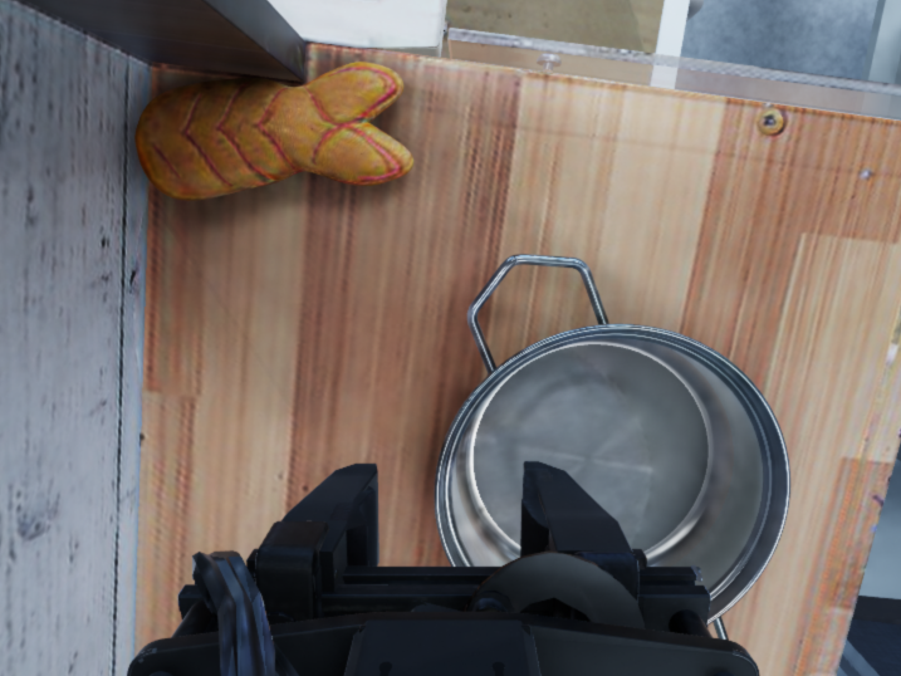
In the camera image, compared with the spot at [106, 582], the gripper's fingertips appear higher.
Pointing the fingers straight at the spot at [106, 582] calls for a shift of 11.0 centimetres left and 4.0 centimetres down.
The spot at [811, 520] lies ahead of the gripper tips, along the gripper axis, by 4.3 centimetres.
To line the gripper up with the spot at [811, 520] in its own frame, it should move 12.2 centimetres right and 2.7 centimetres down.
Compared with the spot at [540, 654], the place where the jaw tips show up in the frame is higher.
